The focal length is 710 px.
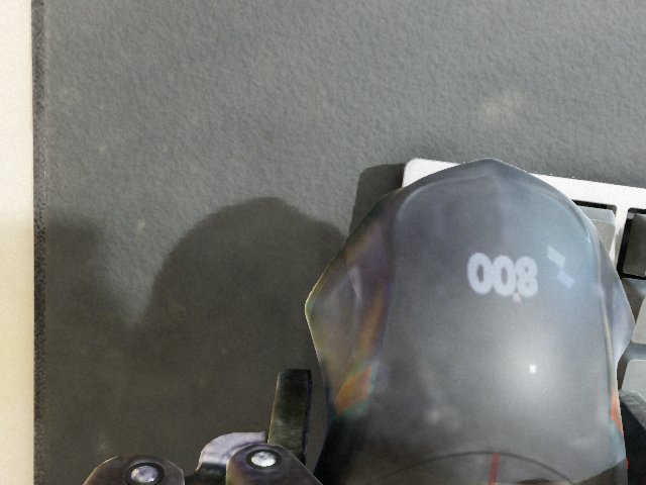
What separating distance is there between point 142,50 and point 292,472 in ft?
0.485

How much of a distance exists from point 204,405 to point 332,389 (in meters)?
0.108

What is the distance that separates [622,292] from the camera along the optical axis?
14.4 centimetres

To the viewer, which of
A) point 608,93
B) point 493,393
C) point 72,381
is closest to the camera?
point 493,393

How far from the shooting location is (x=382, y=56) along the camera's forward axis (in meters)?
0.216

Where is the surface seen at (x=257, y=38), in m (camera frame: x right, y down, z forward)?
(-0.020, -0.061, 0.214)

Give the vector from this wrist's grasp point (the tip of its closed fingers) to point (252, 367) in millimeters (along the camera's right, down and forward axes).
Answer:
(-54, 4, 68)

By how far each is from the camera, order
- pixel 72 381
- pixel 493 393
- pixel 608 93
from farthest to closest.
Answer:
pixel 72 381
pixel 608 93
pixel 493 393

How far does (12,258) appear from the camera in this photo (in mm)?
233

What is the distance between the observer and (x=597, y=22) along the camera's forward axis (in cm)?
21.4

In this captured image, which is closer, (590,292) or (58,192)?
(590,292)

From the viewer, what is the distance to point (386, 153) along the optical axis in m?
0.222

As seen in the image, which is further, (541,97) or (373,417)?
(541,97)

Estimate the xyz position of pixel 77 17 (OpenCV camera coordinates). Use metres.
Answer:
(-0.074, -0.067, 0.213)

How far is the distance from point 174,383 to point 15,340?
2.18 inches

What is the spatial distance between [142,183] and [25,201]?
40 millimetres

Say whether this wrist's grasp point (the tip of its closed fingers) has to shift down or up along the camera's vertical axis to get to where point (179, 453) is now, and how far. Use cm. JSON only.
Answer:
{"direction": "down", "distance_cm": 3.4}

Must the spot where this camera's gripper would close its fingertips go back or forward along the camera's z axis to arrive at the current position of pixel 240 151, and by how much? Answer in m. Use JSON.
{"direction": "forward", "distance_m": 0.052}

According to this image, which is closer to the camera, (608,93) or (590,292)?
(590,292)

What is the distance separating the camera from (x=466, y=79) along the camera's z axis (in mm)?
217

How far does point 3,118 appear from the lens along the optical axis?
22.3cm

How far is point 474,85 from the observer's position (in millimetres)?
217

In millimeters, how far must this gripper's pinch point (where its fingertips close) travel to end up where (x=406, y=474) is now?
43

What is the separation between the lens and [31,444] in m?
0.247

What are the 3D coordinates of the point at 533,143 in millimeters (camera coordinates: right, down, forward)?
(66, -31, 221)

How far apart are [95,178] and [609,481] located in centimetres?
16.8

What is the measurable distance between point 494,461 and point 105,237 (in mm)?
149
